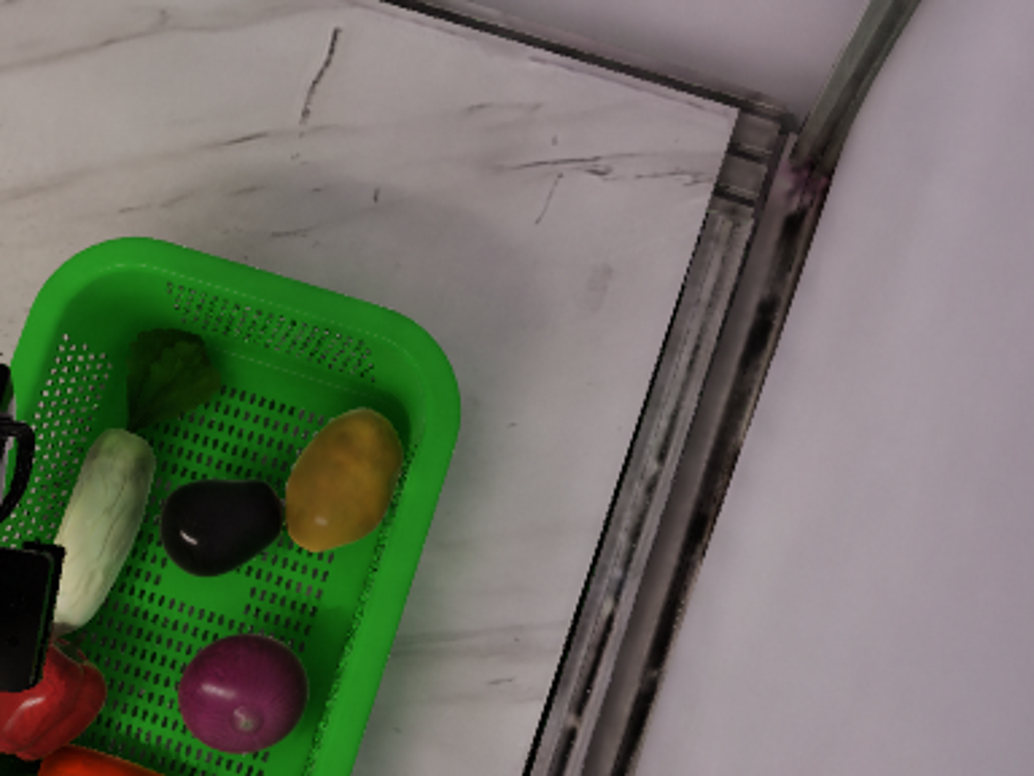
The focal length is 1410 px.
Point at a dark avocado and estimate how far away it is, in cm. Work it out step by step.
Pixel: (238, 534)
Opposite edges: (158, 528), (282, 528)
Apparent span = 282 - 158 = 124 px
Real span: about 7.4 cm
Depth = focal length * real span / apparent span = 1410 * 7.4 / 124 = 84.1 cm
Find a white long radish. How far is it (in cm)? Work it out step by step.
Pixel: (95, 518)
Opposite edges: (70, 633), (188, 331)
Apparent span = sqrt((188 - 70)^2 + (633 - 331)^2) = 324 px
Real span: about 20.2 cm
Depth = focal length * real span / apparent span = 1410 * 20.2 / 324 = 87.9 cm
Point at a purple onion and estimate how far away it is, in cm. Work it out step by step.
Pixel: (257, 669)
Opposite edges: (178, 693), (308, 693)
Apparent span = 308 - 178 = 130 px
Real span: about 7.6 cm
Depth = focal length * real span / apparent span = 1410 * 7.6 / 130 = 82.4 cm
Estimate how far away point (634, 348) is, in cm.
89.6
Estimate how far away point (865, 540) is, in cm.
39.7
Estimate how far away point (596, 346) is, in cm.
89.8
